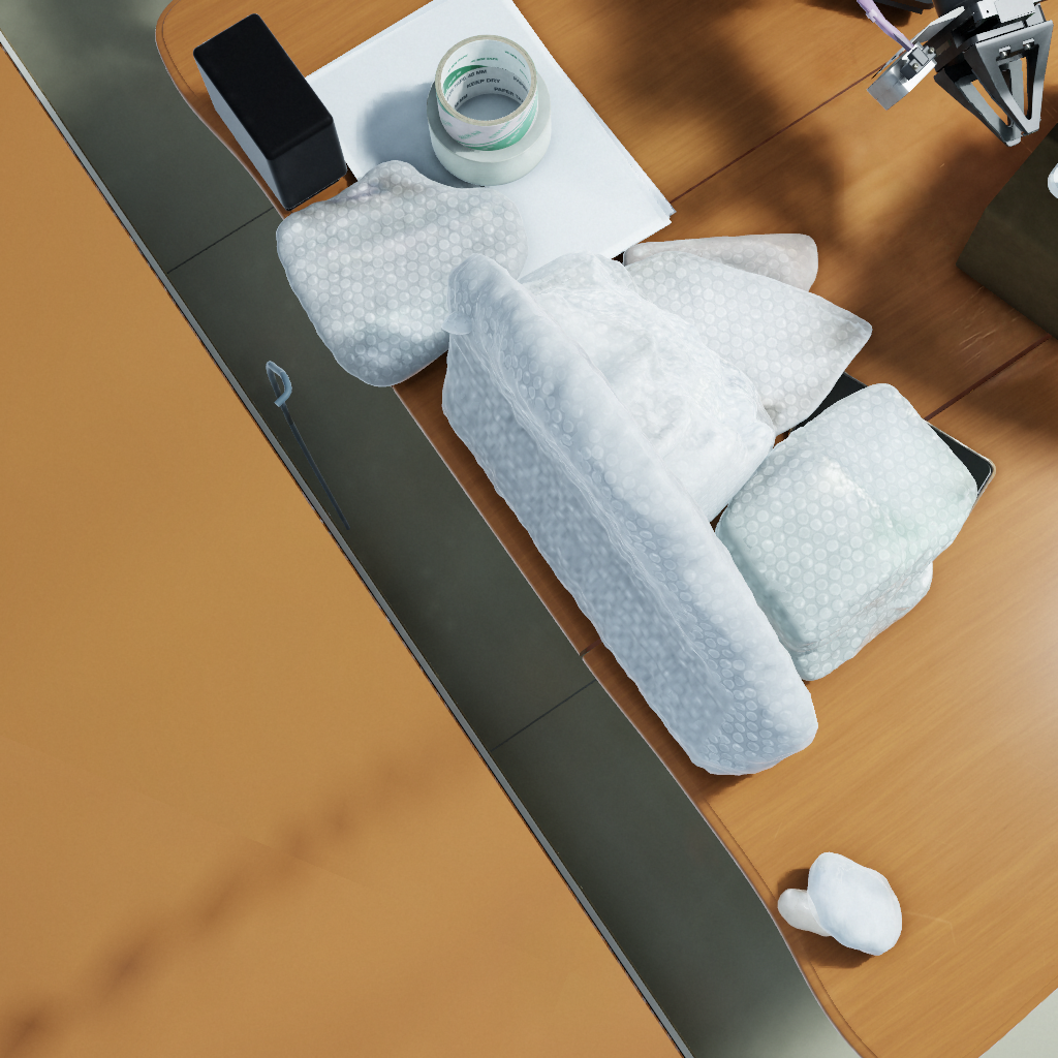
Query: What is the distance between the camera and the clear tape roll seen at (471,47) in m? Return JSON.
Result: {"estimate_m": 1.44}
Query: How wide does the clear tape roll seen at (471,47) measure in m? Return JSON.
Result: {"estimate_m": 0.09}
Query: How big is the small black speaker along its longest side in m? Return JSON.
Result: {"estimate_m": 0.16}
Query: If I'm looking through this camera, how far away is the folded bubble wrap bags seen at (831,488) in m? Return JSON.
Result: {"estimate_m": 1.29}
